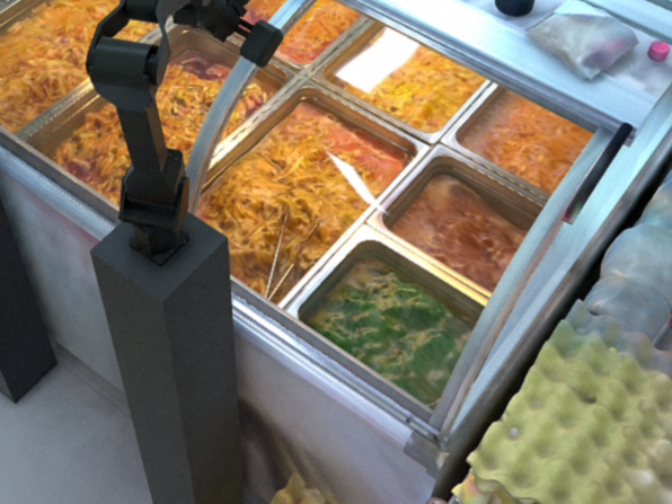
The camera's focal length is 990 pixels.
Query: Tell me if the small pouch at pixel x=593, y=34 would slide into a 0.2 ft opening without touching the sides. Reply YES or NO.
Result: NO
